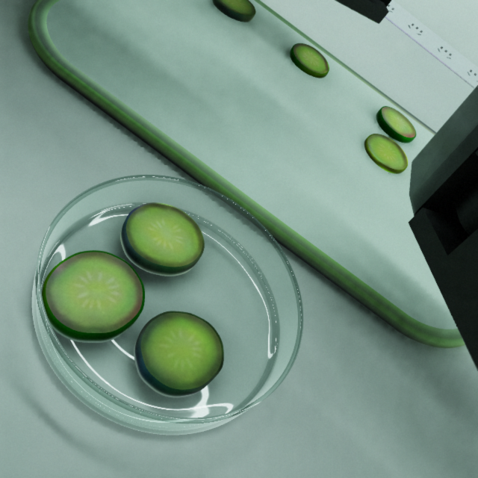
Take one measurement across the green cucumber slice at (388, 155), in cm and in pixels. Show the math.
Real span ≈ 3.3 cm
Edge pixels: (368, 135), (403, 170)
Span in the image = √((403 - 368)² + (170 - 135)²) = 49 px
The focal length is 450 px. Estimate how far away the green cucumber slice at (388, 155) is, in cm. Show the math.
Depth = focal length × real span / span in the image = 450 × 3.3 / 49 = 30.3 cm
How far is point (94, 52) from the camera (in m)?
0.233
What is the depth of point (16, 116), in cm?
19.6
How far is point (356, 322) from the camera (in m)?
0.213
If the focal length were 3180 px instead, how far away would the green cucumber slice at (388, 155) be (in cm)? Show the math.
Depth = focal length × real span / span in the image = 3180 × 3.3 / 49 = 214.2 cm
